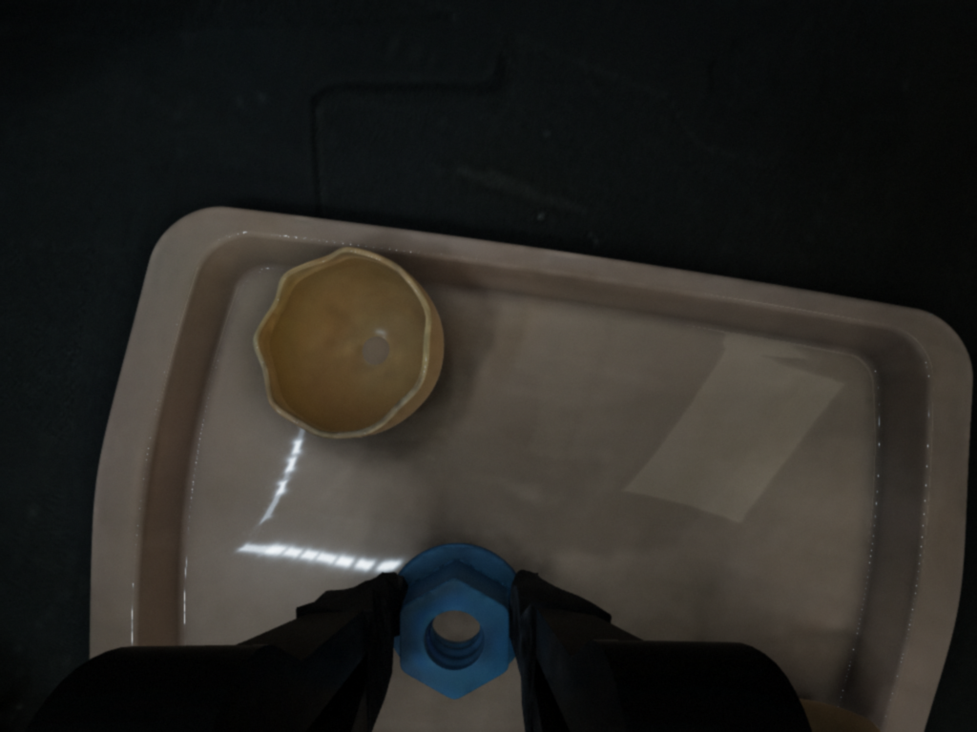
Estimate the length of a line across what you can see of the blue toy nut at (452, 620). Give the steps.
Real span ≈ 2.4 cm
Endpoints: (399, 620), (509, 621)
Span in the image = √((509 − 399)² + (621 − 620)²) = 110 px
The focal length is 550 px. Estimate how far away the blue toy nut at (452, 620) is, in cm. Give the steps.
Distance from the camera = focal length × real span ÷ span in the image = 550 × 2.4 ÷ 110 = 12.0 cm
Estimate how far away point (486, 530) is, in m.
0.150
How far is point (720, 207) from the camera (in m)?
0.155
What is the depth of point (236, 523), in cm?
15.2
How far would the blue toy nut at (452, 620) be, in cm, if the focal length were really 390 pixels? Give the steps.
Distance from the camera = focal length × real span ÷ span in the image = 390 × 2.4 ÷ 110 = 8.5 cm
